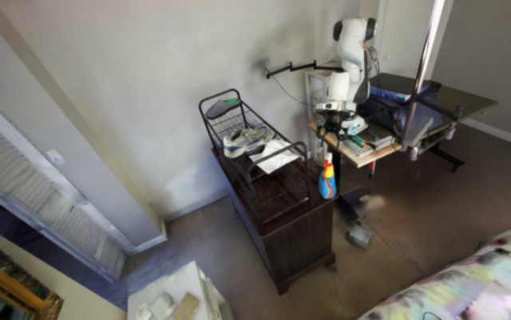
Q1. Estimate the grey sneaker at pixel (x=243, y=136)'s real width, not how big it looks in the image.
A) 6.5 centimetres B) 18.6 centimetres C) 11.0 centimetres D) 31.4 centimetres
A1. C

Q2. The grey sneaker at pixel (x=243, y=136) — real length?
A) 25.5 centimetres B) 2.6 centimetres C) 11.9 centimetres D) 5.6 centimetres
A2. A

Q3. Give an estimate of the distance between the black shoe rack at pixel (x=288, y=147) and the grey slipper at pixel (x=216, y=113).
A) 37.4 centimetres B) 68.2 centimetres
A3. B

